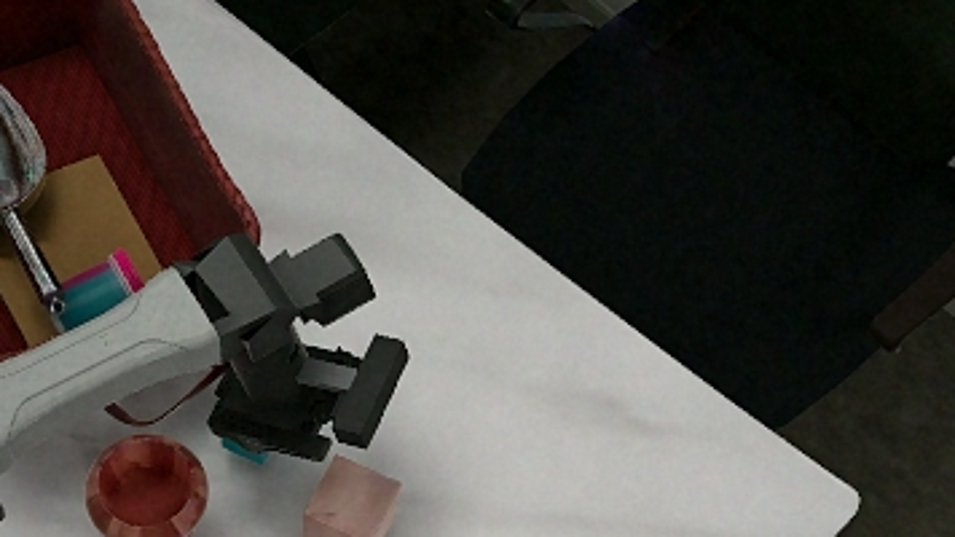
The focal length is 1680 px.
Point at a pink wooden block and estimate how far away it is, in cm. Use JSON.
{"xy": [344, 490], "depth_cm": 140.6}
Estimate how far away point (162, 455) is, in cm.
140.7
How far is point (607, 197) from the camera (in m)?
2.002
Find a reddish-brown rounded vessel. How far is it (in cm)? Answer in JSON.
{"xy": [156, 508], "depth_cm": 142.7}
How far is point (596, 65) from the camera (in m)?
2.065
